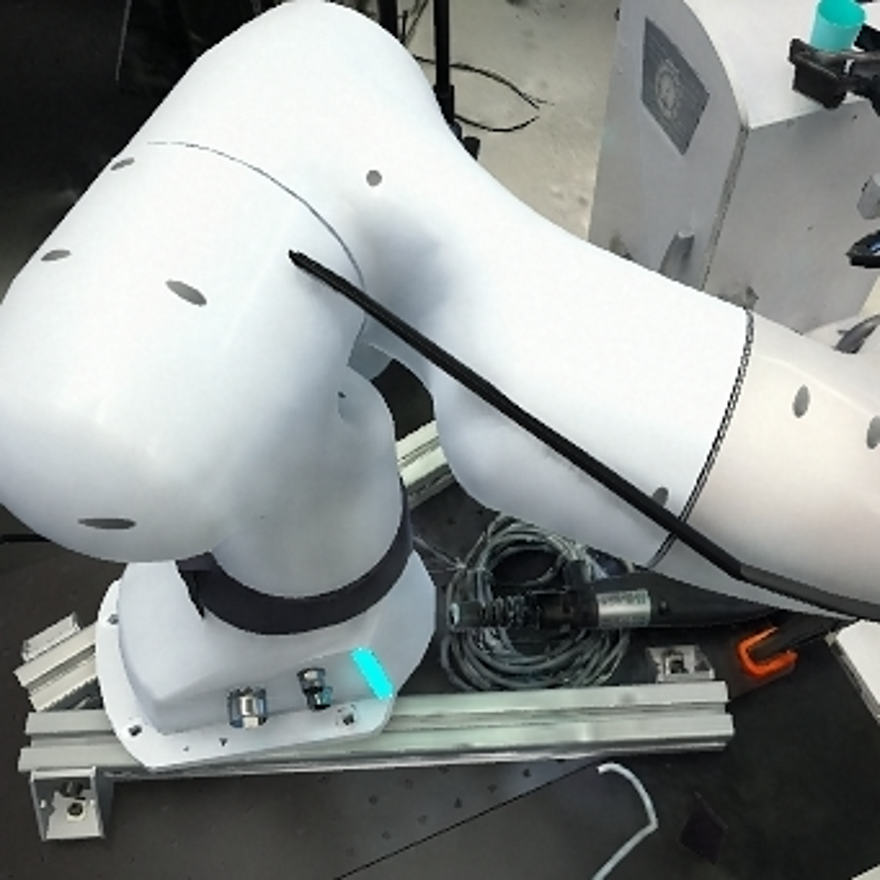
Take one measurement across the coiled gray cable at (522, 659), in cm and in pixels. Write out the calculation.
Real size ≈ 12.8 cm
Endpoints: (441, 659), (619, 659)
Size in pixels = 619 - 441 = 178 px
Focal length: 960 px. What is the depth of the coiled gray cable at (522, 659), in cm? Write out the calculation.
Depth = focal length × real size / size in pixels = 960 × 12.8 / 178 = 69.0 cm
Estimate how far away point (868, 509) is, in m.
0.34
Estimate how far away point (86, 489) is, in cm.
29.5
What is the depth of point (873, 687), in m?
1.05
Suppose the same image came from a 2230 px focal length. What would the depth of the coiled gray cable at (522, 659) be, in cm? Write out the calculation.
Depth = focal length × real size / size in pixels = 2230 × 12.8 / 178 = 160.4 cm
